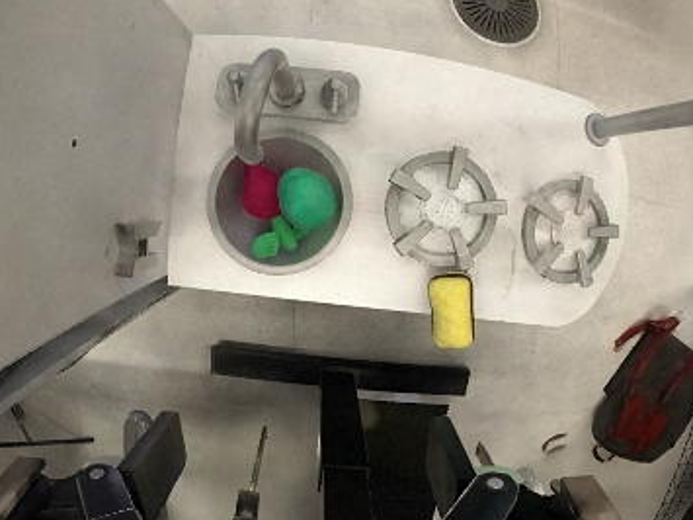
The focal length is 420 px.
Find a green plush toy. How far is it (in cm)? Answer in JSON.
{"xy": [299, 186], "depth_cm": 43.2}
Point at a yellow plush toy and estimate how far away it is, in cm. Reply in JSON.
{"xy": [444, 296], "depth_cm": 44.0}
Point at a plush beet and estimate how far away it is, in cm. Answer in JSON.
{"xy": [260, 188], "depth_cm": 45.9}
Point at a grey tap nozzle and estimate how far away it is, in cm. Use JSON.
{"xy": [258, 90], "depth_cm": 27.9}
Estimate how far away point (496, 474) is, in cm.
9.1
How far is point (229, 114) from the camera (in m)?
0.432
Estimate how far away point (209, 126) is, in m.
0.436
